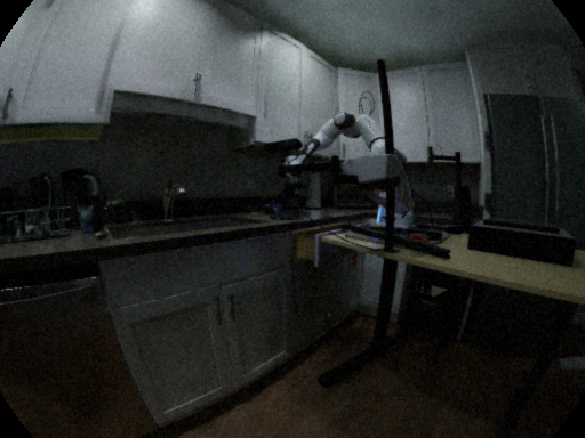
| the point at (350, 380) depth (centimeters) | 112.8 |
| depth reading for the point at (373, 69) (centimeters) | 205.1 |
| larger camera distance the point at (406, 356) or the cabinet door at (159, 340) | point at (406, 356) |
| the point at (149, 196) camera depth (centimeters) | 114.0 |
